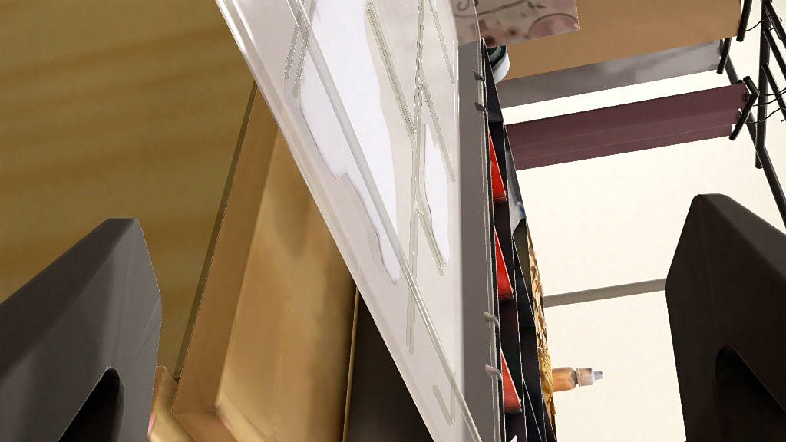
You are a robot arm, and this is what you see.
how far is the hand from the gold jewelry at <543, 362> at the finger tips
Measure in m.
0.326
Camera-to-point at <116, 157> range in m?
0.263
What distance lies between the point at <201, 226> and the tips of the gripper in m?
0.150
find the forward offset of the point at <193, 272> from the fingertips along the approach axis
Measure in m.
0.085
